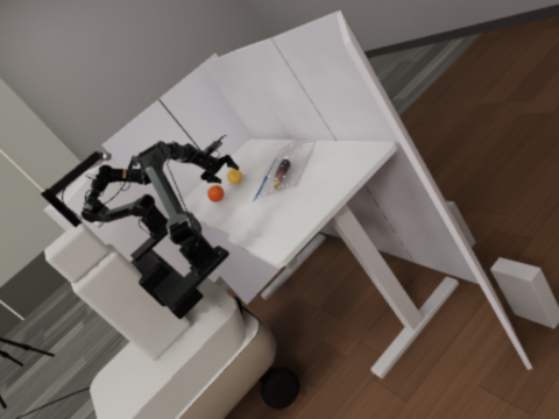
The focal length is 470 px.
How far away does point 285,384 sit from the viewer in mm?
1935

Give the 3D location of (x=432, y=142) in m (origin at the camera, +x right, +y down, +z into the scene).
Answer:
(0.971, -0.425, 2.948)

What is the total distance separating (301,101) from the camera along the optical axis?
190.5 cm

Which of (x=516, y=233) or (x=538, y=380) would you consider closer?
(x=538, y=380)

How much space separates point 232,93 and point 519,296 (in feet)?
5.271

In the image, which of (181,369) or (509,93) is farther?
(509,93)

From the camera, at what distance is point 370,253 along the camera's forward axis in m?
1.700

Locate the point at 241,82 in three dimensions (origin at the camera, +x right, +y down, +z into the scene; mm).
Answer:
(-181, -608, 2228)

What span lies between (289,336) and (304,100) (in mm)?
1167

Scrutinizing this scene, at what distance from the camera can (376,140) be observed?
1.693m

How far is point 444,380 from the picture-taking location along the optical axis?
1.661 m

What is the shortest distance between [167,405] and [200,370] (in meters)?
0.165

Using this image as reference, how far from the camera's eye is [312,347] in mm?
2177

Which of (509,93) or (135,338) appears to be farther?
(509,93)

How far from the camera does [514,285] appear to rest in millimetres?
1552

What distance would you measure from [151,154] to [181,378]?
2.673 ft

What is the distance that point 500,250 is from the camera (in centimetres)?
196.0

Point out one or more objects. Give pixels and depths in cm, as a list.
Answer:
- clear zip bag (290, 174): 174.7 cm
